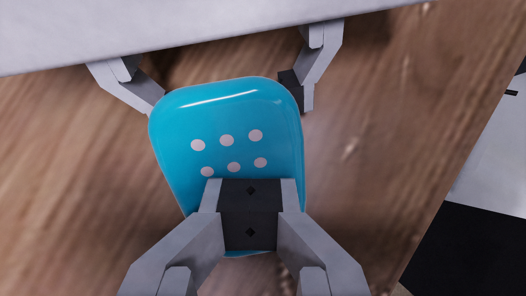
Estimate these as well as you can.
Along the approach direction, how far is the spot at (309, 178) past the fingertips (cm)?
It's 4.1 cm.
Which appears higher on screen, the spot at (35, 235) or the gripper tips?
The gripper tips are higher in the image.
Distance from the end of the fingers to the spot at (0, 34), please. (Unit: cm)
9.4 cm in a straight line.
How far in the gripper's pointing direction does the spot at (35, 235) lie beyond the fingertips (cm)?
I'd say 2.2 cm.
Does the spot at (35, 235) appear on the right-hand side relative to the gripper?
no
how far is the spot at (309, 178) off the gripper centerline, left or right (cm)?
Looks like 3.0 cm to the right.
